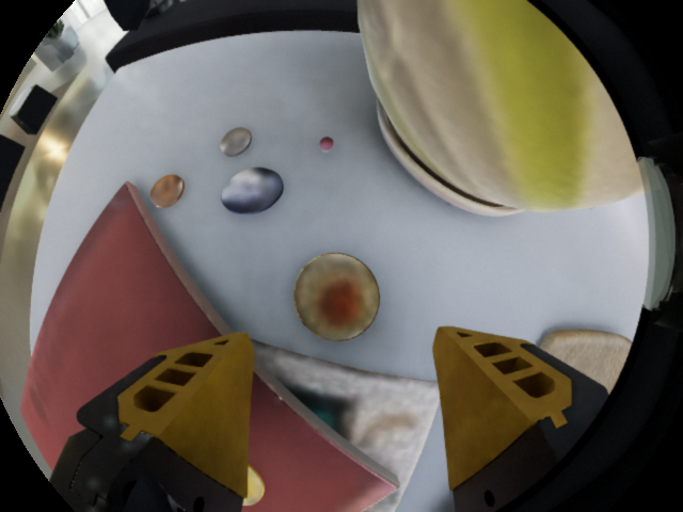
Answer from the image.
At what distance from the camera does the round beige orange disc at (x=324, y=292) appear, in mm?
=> 131 millimetres.
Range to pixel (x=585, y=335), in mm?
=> 115 millimetres.
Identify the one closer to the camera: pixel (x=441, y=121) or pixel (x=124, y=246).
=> Pixel (x=441, y=121).
